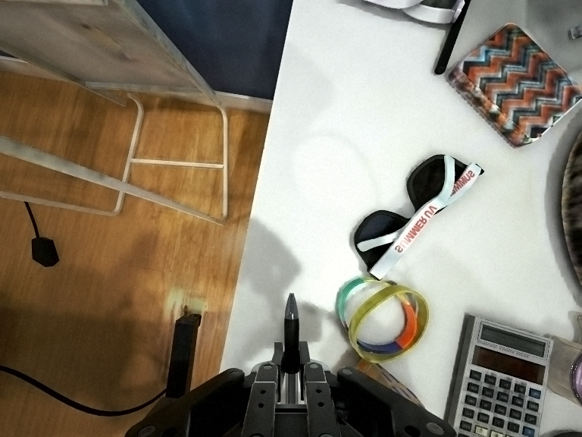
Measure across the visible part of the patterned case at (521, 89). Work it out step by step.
Actual size: about 10.5 cm
Opposite edges: (477, 46), (555, 123)
Size in the image = sqrt((555 - 477)^2 + (123 - 46)^2) = 110 px
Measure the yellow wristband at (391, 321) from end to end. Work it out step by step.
Actual size: about 7.3 cm
Opposite edges: (359, 354), (419, 294)
Size in the image = sqrt((419 - 359)^2 + (354 - 294)^2) = 85 px
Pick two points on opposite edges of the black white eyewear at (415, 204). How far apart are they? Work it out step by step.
Actual size: about 13.4 cm
Opposite edges: (362, 260), (458, 160)
Size in the image = sqrt((458 - 362)^2 + (260 - 160)^2) = 139 px
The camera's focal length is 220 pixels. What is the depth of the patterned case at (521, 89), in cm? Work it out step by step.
Distance = focal length * actual size / size in the image = 220 * 10.5 / 110 = 21.0 cm
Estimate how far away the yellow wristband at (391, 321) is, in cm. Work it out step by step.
Distance = focal length * actual size / size in the image = 220 * 7.3 / 85 = 18.9 cm
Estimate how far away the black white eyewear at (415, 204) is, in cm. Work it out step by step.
Distance = focal length * actual size / size in the image = 220 * 13.4 / 139 = 21.2 cm
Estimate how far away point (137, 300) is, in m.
0.927
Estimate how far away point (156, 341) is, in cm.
91.0
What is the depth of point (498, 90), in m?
0.217
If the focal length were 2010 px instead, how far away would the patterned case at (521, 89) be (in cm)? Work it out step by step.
Distance = focal length * actual size / size in the image = 2010 * 10.5 / 110 = 191.9 cm
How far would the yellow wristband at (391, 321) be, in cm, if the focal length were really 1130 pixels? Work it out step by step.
Distance = focal length * actual size / size in the image = 1130 * 7.3 / 85 = 97.0 cm
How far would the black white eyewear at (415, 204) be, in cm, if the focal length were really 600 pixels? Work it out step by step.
Distance = focal length * actual size / size in the image = 600 * 13.4 / 139 = 57.8 cm
